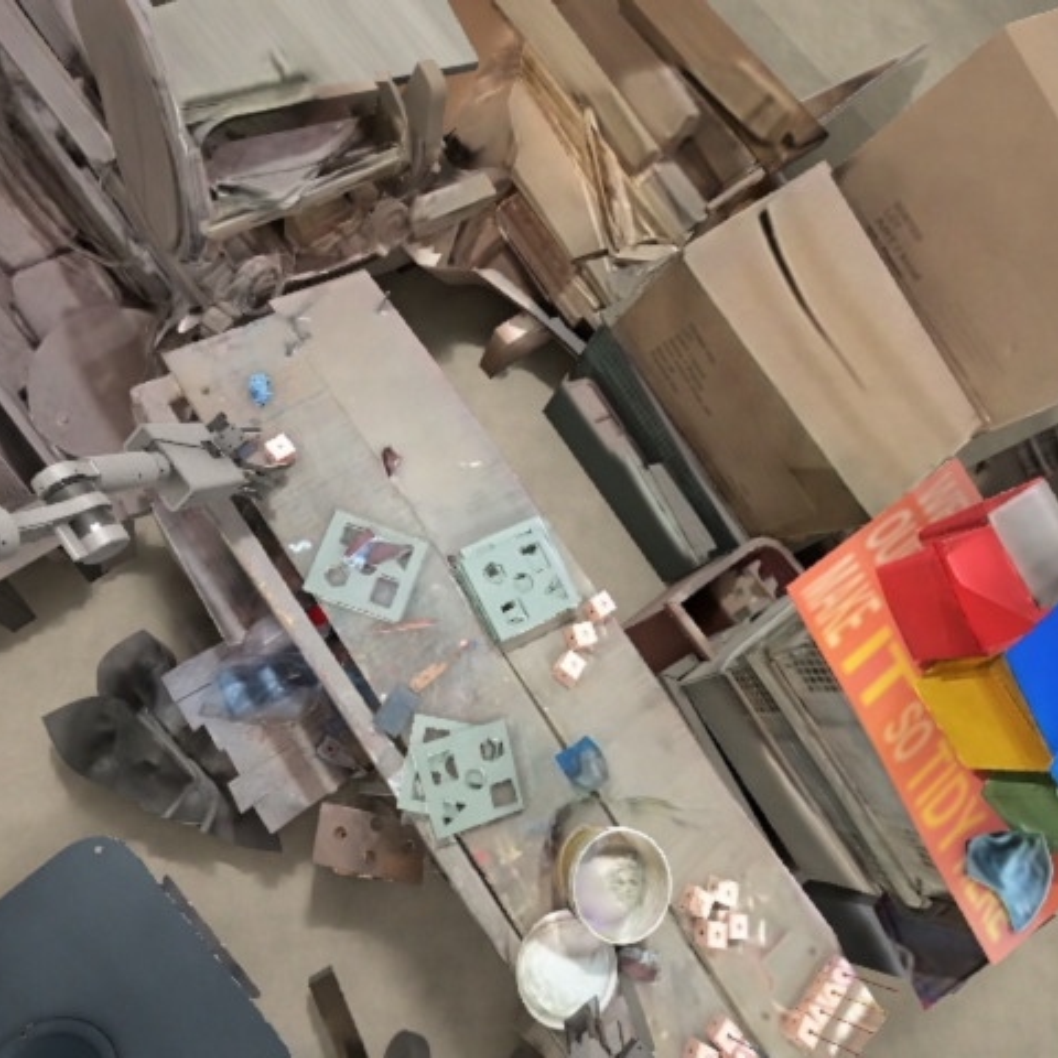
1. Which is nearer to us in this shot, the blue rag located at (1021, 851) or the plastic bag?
the blue rag
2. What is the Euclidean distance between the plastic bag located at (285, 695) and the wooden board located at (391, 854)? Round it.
about 30 centimetres
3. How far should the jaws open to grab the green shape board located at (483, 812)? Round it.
about 12 centimetres
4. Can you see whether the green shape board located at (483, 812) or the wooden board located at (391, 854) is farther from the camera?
the wooden board
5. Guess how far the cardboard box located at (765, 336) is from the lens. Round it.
about 138 centimetres
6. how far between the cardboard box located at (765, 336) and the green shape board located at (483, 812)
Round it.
about 93 centimetres
